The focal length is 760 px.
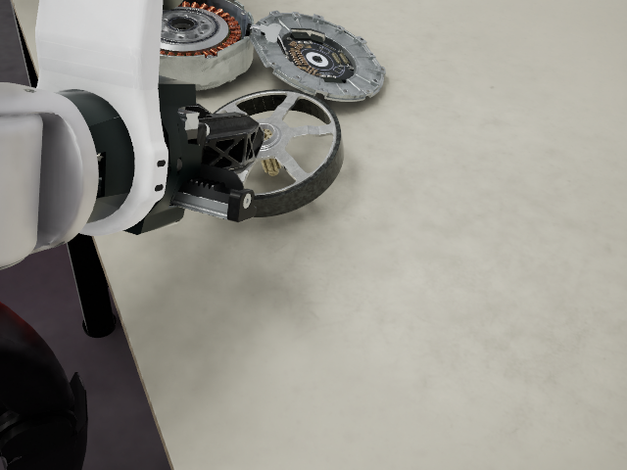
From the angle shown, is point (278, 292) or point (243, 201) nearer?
point (243, 201)

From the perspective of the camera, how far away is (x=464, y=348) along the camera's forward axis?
354 millimetres

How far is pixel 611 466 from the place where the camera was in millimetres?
312

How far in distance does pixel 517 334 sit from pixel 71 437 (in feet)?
2.117

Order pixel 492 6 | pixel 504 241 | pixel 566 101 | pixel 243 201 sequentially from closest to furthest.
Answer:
pixel 243 201, pixel 504 241, pixel 566 101, pixel 492 6

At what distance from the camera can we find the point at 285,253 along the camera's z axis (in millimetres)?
395

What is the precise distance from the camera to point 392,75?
20.88 inches

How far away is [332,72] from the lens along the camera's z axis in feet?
1.665

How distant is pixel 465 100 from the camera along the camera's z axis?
51.2 cm

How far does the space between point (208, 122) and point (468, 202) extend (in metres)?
0.171

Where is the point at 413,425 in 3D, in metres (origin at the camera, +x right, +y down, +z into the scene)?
(0.043, 0.081, 0.322)

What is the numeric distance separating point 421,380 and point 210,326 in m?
0.101

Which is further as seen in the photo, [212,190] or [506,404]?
[506,404]

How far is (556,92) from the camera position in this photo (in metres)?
0.526

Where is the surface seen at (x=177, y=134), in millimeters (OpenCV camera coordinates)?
(-53, -39, 298)

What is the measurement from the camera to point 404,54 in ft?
1.816

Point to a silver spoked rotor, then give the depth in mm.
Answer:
[312,182], 399 mm

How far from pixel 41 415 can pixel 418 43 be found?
529 millimetres
